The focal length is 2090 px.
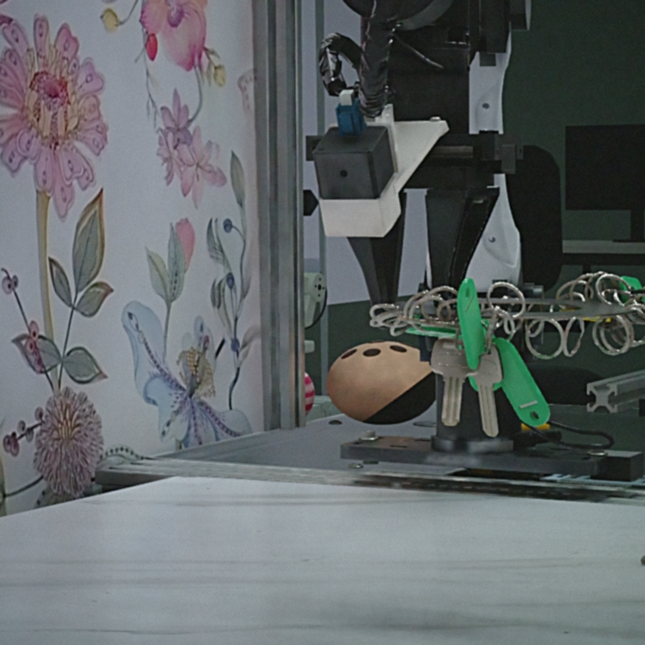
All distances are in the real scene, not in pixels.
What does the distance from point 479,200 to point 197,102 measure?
2.384 feet

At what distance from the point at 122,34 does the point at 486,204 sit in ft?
2.111

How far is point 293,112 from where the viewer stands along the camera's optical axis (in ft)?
6.105

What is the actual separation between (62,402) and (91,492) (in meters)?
0.082

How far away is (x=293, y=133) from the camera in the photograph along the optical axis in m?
1.862

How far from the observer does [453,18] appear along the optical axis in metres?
1.069

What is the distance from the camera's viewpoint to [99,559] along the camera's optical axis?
122.7cm

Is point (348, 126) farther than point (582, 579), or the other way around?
point (582, 579)

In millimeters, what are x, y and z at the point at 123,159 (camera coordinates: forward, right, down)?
(1671, -160, -131)

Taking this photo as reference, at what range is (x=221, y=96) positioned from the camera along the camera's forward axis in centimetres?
180.5

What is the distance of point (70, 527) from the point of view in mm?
1349

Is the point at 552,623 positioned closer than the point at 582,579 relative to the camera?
Yes

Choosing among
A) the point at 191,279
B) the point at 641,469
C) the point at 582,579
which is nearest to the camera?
the point at 582,579

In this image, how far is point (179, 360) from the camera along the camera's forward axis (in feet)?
5.735

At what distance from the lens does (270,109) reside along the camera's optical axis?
185.4 centimetres

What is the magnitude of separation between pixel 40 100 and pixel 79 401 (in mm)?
234

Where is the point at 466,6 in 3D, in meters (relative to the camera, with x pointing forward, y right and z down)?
(1.079, 0.074, -0.163)
